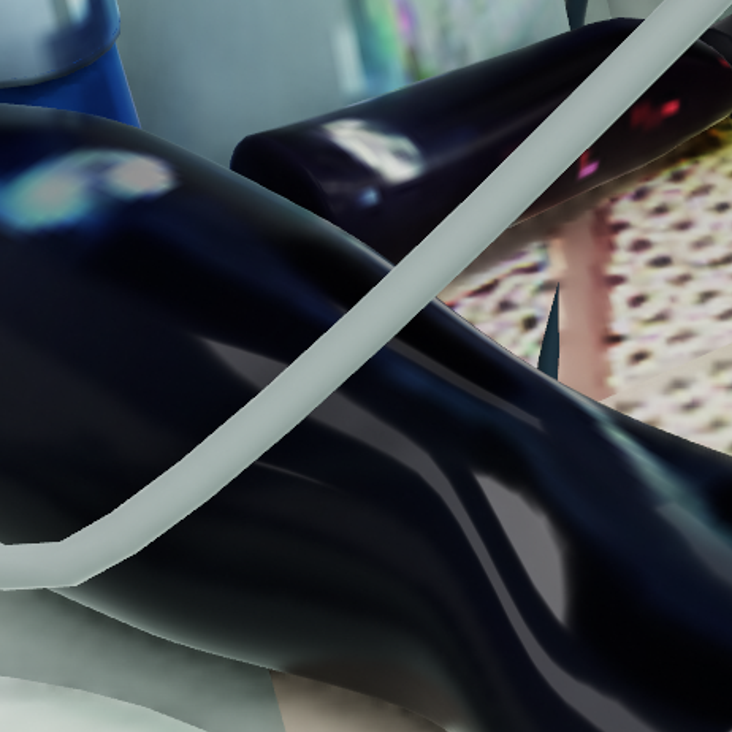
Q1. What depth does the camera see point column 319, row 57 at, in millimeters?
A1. 525 mm

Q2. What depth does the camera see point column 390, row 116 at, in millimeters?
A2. 494 mm

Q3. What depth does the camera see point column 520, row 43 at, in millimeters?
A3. 548 mm

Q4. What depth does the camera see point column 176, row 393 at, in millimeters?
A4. 402 mm

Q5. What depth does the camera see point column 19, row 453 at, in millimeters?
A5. 417 mm

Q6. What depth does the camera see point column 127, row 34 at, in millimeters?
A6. 540 mm

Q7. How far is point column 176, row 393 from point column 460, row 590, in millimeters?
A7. 59 mm

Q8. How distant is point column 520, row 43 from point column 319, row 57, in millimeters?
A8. 51 mm

